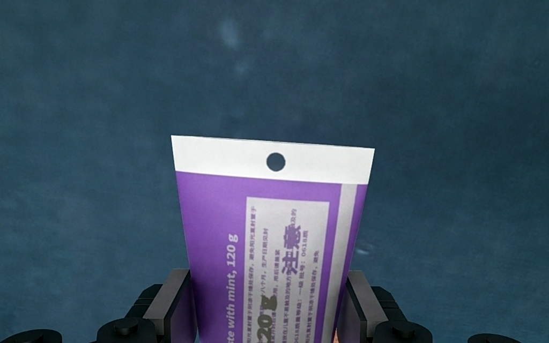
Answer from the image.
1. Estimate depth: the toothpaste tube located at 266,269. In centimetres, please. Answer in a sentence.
The distance from the camera to the toothpaste tube located at 266,269 is 12.9 cm.
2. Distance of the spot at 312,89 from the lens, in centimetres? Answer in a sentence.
Relative to the camera, the spot at 312,89 sits at a depth of 30.1 cm.
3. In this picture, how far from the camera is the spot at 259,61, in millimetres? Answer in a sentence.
The z-distance from the camera to the spot at 259,61 is 293 mm.
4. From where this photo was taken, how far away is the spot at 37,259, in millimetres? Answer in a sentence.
The estimated depth of the spot at 37,259 from the camera is 349 mm.
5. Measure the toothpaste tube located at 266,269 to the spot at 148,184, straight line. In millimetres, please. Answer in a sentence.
Measured in 3D, the distance from the toothpaste tube located at 266,269 to the spot at 148,184 is 214 mm.
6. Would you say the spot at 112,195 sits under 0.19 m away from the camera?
no
